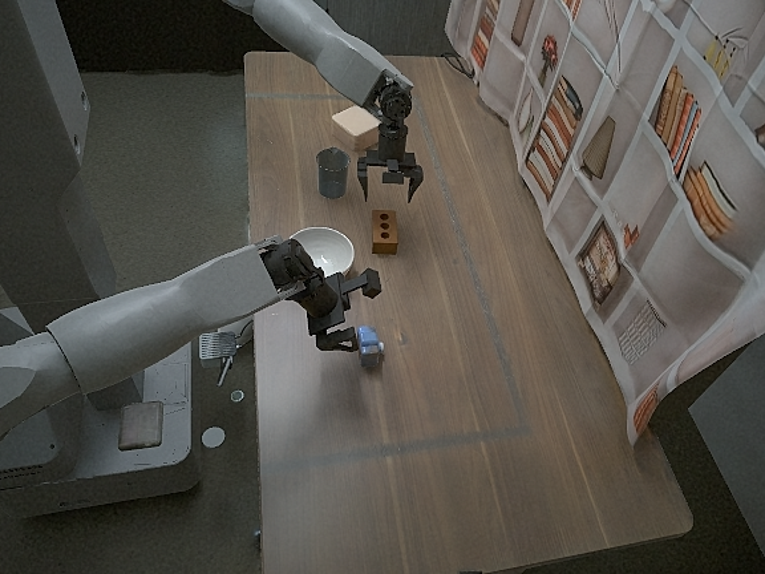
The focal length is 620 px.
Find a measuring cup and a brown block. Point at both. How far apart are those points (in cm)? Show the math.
Measuring cup: pixel (330, 189), depth ≈ 142.2 cm
Brown block: pixel (388, 231), depth ≈ 136.4 cm
Difference across the image ≈ 17.4 cm
Depth difference = 142.2 − 136.4 = 5.8 cm
Distance = √(difference across the image² + depth difference²) = √(17.4² + 5.8²) = 18.3 cm
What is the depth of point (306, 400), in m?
1.122
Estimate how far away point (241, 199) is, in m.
2.593
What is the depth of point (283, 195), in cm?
143.5
